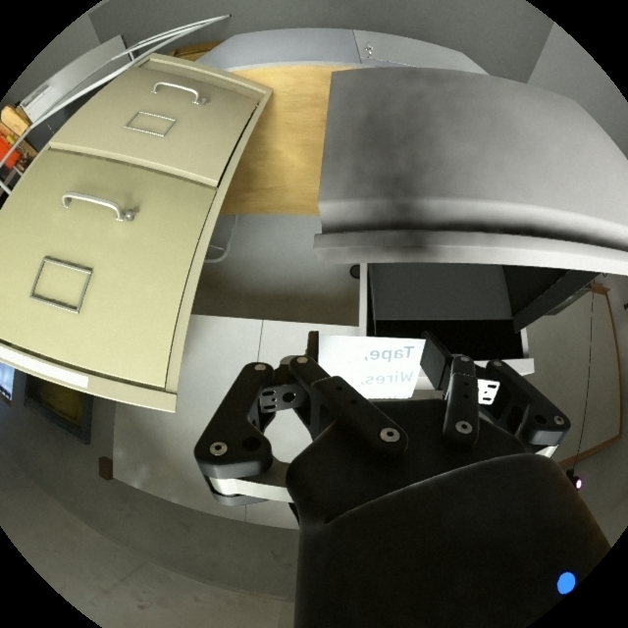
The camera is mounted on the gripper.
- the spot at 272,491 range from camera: 6.4 cm
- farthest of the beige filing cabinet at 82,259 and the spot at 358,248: The beige filing cabinet at 82,259
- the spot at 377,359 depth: 15.9 cm
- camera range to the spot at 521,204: 12.1 cm
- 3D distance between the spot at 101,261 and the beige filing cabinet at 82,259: 2.9 cm
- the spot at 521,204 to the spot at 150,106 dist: 58.1 cm
